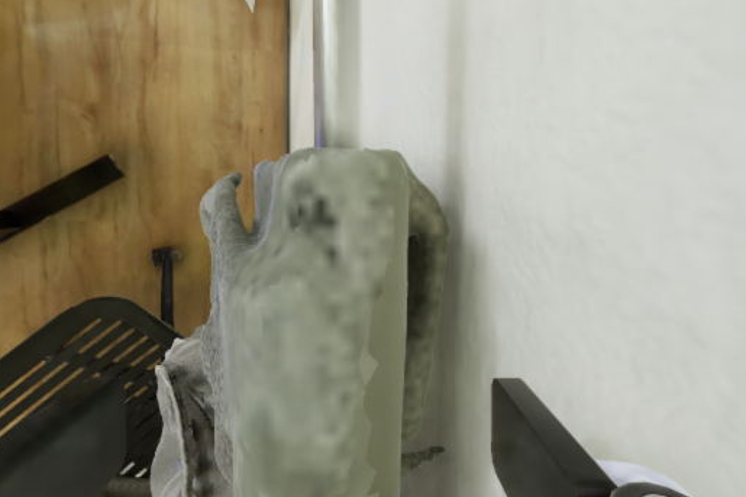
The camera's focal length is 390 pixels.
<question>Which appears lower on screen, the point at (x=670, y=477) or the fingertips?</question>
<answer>the point at (x=670, y=477)</answer>
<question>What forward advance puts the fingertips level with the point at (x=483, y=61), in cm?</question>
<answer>7cm</answer>
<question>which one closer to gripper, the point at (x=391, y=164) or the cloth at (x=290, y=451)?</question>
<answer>the cloth at (x=290, y=451)</answer>
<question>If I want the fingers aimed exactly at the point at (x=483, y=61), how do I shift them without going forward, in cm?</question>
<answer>right 7cm, up 11cm</answer>
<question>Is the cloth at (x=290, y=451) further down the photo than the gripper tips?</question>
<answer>yes</answer>
